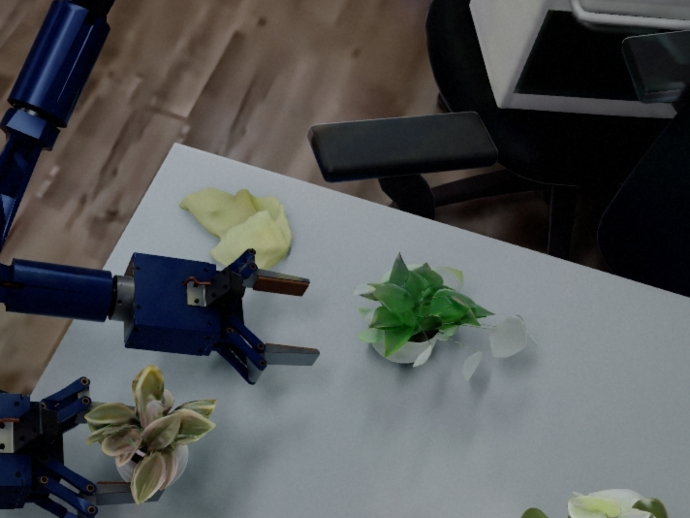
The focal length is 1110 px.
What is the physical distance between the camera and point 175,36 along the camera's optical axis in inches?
98.02

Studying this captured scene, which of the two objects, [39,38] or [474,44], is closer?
[39,38]

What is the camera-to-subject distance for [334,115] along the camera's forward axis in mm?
2386

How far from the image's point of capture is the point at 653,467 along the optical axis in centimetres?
109.0

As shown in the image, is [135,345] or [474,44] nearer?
[135,345]

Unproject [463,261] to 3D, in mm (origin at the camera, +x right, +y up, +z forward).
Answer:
(130, -3, 1221)

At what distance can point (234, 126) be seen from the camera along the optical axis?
2.340 m

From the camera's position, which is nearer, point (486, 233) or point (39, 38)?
point (39, 38)

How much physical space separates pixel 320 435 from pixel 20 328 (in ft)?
3.534

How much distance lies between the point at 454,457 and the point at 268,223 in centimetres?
31.7

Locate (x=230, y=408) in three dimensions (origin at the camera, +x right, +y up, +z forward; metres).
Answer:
(-0.113, -0.147, 1.083)

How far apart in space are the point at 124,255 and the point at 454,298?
14.24 inches

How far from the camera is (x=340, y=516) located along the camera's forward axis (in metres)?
1.027

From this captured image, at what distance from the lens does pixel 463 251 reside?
4.031 ft

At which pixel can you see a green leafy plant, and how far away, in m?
(402, 307), 1.081 m

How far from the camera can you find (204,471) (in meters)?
1.040

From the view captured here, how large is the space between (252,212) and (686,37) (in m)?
0.708

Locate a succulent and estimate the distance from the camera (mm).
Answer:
(149,435), 871 mm

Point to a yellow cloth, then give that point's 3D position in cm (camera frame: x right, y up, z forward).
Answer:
[264,222], at (-8.7, 3.9, 118.4)

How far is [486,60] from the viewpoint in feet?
5.972
